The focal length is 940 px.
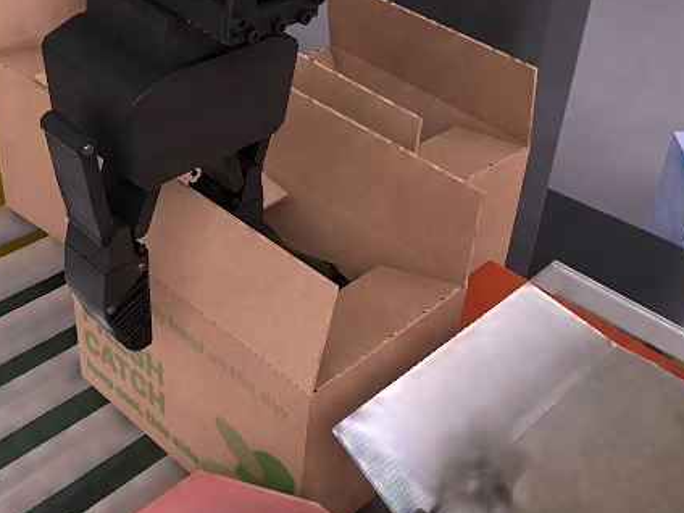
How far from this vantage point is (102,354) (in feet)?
1.719

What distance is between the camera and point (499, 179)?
0.564 meters

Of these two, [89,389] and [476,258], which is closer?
[476,258]

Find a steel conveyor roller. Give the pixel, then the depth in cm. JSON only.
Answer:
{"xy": [54, 312], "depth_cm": 60.9}

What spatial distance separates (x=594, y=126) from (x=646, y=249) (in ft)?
2.786

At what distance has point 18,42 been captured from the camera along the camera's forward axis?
63.1 cm

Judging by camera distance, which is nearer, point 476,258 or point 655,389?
point 655,389

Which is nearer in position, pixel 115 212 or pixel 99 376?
pixel 115 212

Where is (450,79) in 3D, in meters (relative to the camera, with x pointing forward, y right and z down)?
(0.590, 0.069, -0.111)

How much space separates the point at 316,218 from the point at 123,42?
0.681 ft

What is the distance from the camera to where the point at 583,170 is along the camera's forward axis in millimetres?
1865

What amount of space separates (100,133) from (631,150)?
5.738 ft

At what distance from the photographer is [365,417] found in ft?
1.206

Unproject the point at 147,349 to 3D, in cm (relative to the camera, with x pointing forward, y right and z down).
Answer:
(48.2, -9.9, 4.7)

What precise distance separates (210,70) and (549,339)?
19.4cm

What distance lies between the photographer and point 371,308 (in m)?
0.457

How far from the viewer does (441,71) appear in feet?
1.943

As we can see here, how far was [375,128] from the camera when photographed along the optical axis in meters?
0.500
